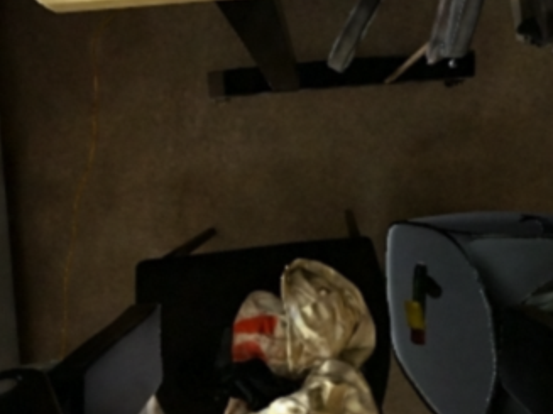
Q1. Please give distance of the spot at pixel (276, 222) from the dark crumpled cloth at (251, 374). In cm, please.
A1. 61.9

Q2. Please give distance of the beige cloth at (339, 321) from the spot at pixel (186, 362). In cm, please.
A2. 29.4

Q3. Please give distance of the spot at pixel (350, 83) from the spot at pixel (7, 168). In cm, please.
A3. 110.1

